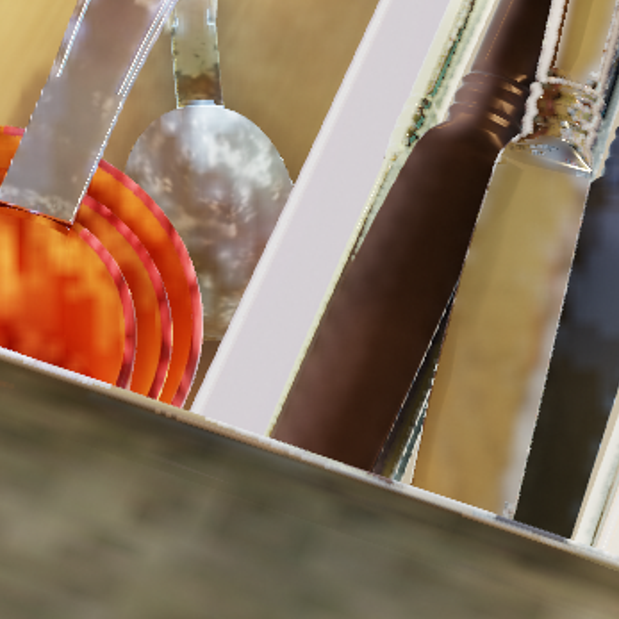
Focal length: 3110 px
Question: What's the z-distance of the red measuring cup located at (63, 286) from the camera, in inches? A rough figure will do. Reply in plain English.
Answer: It's roughly 22 in from the lens.

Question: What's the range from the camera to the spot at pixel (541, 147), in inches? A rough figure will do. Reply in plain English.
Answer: The spot at pixel (541, 147) sits about 23 in away.

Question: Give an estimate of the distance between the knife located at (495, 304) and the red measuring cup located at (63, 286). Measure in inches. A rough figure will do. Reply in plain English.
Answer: ~3 in

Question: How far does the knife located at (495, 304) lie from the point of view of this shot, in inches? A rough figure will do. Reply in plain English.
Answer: 22 in from the camera.

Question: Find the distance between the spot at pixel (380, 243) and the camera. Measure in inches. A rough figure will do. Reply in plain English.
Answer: Approximately 23 in.

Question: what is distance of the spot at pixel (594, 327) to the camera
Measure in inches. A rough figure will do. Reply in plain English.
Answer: 22 in.

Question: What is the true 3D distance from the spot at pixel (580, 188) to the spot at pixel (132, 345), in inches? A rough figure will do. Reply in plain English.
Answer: ~4 in

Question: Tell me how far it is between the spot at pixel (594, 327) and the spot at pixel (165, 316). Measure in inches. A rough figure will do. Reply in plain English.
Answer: 3 in

